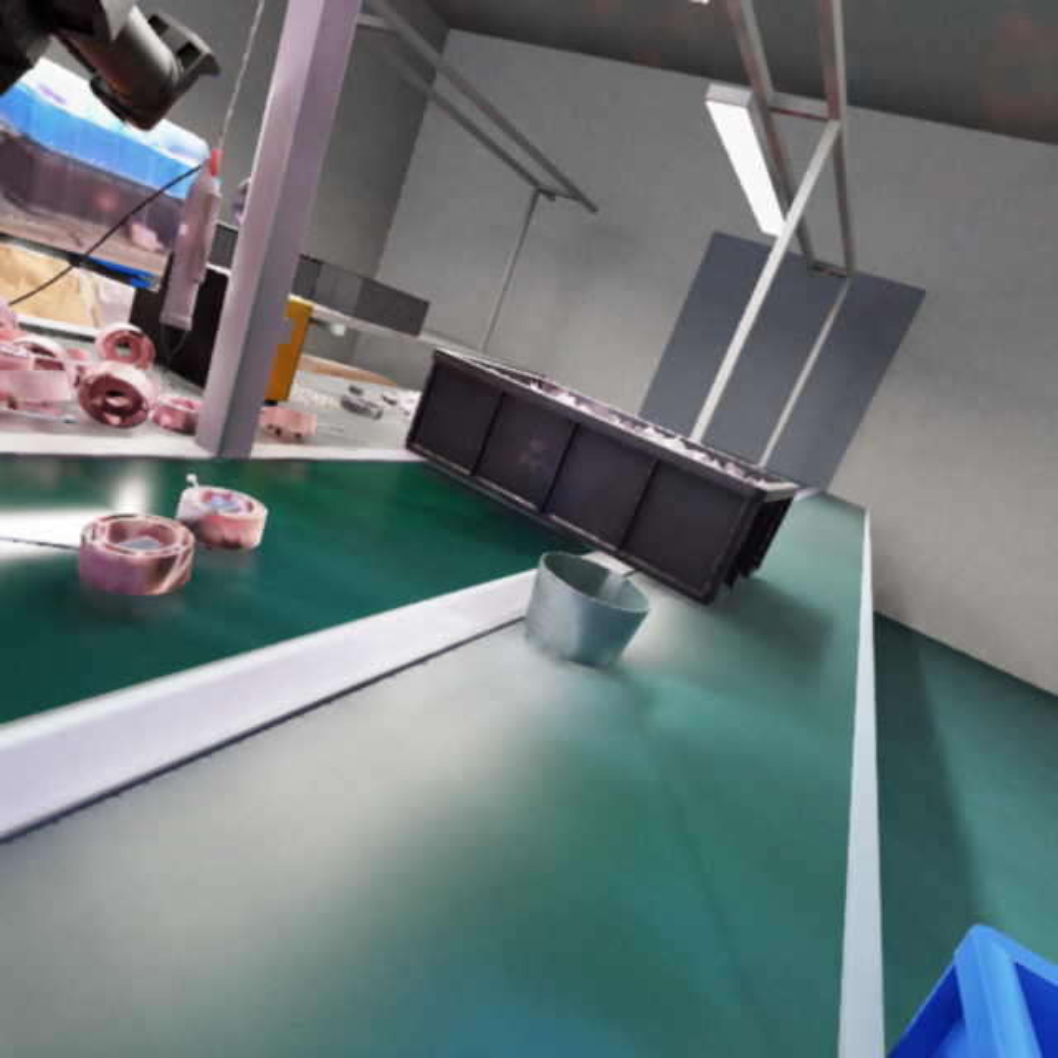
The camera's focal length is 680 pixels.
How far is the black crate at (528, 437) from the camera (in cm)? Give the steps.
True size ≈ 52.7 cm
Edges: (417, 405), (766, 552)
Size in the image = √((766 - 417)² + (552 - 405)²) = 379 px
Depth = focal length × true size / size in the image = 680 × 52.7 / 379 = 94.6 cm
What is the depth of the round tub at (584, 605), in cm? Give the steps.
True size ≈ 8.5 cm
Edges: (532, 586), (632, 636)
Size in the image = √((632 - 532)² + (636 - 586)²) = 112 px
Depth = focal length × true size / size in the image = 680 × 8.5 / 112 = 51.6 cm
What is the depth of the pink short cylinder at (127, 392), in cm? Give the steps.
True size ≈ 6.1 cm
Edges: (99, 421), (145, 375)
Size in the image = √((145 - 99)² + (421 - 375)²) = 65 px
Depth = focal length × true size / size in the image = 680 × 6.1 / 65 = 63.8 cm
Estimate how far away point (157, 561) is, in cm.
37.0
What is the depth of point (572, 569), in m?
0.576
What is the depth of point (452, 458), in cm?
93.8
